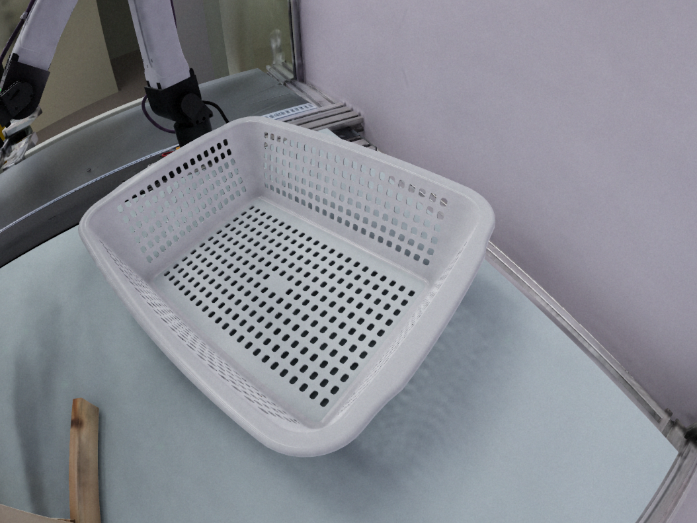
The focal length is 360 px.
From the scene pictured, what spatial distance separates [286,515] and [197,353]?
142mm

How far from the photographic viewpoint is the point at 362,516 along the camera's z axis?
0.226 m

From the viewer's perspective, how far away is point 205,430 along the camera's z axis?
27.4 cm

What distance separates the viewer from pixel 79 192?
0.536m

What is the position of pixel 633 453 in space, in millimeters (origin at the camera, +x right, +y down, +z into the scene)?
(262, 183, 227)

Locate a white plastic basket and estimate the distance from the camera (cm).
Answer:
(230, 382), 21.5 cm

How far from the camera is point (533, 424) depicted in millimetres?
265

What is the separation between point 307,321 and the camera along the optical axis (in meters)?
0.344

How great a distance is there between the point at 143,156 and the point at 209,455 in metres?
0.576

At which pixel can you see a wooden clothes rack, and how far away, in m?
(84, 514), 0.190 m

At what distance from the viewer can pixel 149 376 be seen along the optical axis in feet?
1.008

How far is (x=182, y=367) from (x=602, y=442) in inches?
13.75

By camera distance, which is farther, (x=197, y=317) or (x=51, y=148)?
(x=51, y=148)

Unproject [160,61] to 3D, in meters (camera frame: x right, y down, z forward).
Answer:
(-0.271, -0.278, 0.408)

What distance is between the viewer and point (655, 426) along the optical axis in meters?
0.238

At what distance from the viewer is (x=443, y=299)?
0.760ft

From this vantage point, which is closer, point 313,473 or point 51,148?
point 313,473

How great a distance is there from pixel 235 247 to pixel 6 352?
0.359 m

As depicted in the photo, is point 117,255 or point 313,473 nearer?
point 313,473
